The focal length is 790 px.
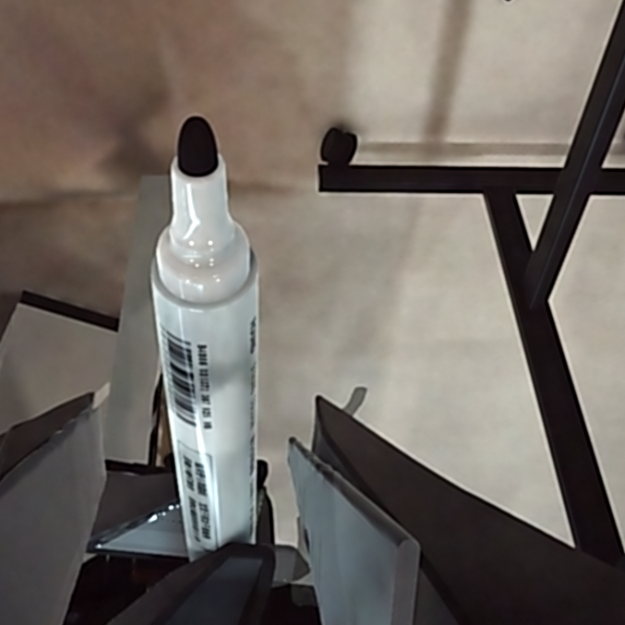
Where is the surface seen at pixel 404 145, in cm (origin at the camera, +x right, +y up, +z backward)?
(14.2, 26.1, -122.0)

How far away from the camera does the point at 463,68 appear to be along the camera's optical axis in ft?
3.657

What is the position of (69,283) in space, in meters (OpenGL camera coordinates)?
(-0.452, 0.053, -1.433)

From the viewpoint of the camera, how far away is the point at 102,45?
1044mm

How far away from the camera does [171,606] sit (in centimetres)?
17.5

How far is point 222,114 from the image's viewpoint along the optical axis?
1150 millimetres

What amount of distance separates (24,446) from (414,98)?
43.89 inches

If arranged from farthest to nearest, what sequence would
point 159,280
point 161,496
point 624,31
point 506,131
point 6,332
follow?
point 6,332, point 506,131, point 624,31, point 161,496, point 159,280

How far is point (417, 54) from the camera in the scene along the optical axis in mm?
1090

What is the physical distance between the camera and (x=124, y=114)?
1138mm

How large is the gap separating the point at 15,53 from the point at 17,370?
1.827 ft

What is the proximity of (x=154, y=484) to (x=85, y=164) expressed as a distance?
1096 mm

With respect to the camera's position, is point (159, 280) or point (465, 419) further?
point (465, 419)

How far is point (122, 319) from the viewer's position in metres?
1.053

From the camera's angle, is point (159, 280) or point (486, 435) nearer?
point (159, 280)

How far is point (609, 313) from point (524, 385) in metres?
0.267

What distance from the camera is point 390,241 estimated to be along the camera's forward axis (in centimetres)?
138.9
